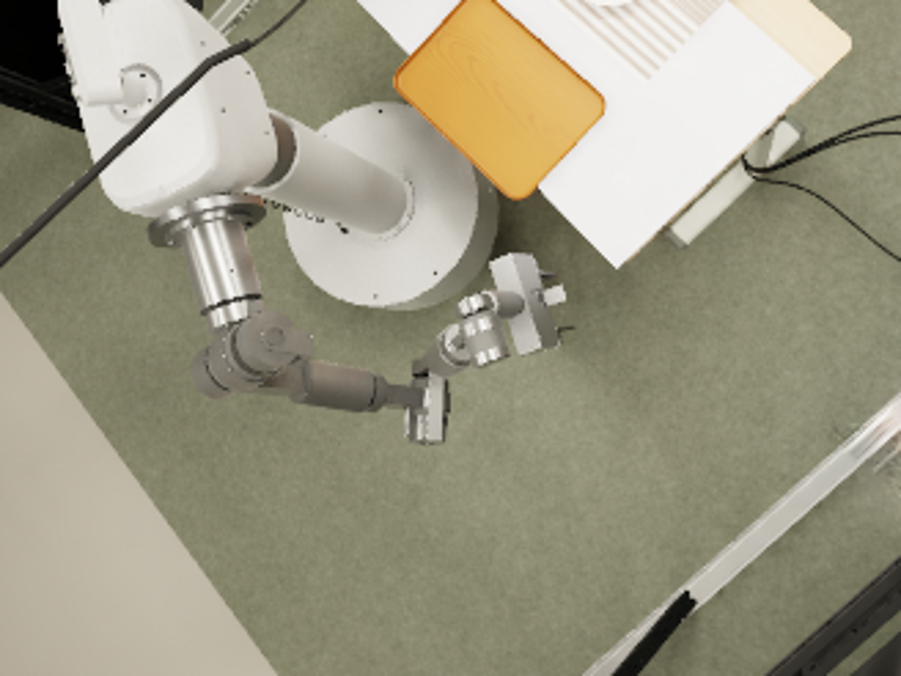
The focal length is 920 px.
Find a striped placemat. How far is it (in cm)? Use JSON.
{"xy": [646, 42], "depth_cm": 174.4}
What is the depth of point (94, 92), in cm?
114.1
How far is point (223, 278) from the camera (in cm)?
132.9
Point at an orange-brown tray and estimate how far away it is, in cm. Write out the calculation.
Position in the image: (528, 108)
Edge pixels: (432, 30), (565, 155)
Size in the image = √((565 − 432)² + (155 − 30)²) = 183 px
True size ≈ 37.7 cm
Distance from the camera = focal length × true size / size in the image = 920 × 37.7 / 183 = 189.5 cm
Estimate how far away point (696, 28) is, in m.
1.723
